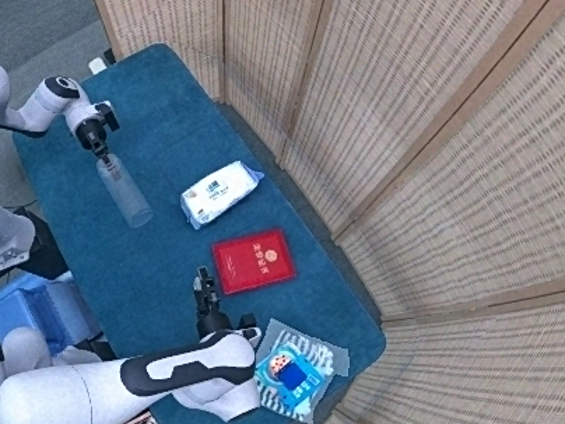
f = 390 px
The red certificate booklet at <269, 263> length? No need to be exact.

22 centimetres

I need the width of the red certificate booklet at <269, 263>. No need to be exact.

15 centimetres

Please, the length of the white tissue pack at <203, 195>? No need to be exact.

24 centimetres

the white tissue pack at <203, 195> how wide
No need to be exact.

11 centimetres

